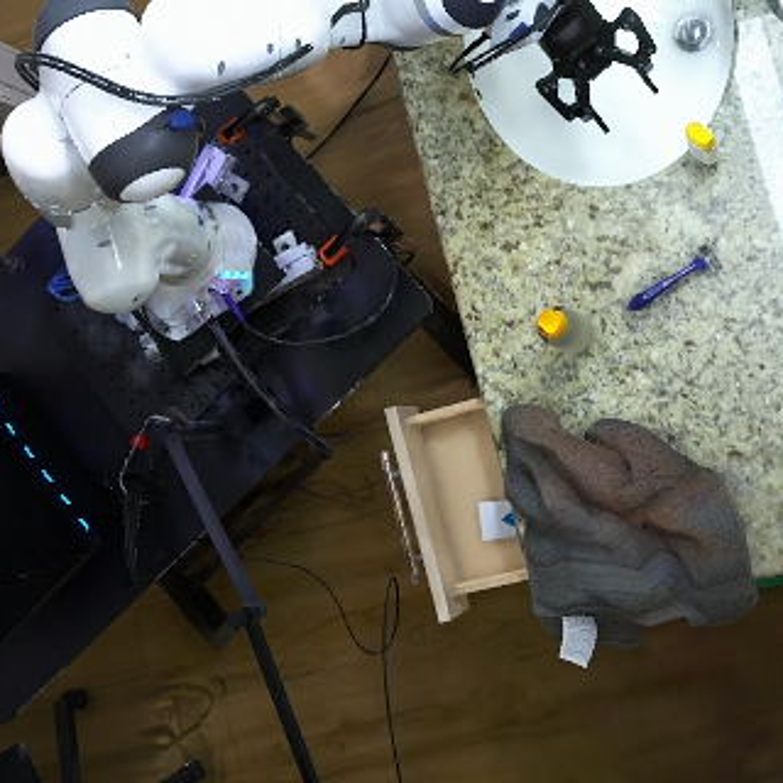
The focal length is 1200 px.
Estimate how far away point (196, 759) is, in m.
2.627
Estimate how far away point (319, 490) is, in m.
2.573
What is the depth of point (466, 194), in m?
1.623
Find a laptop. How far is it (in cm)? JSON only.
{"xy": [1, 500], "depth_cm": 172.8}
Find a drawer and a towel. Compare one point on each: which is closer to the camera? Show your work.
Drawer: at (439, 439), depth ≈ 177.9 cm
Towel: at (674, 529), depth ≈ 146.9 cm
Compare the depths: 146.9 < 177.9
Answer: towel
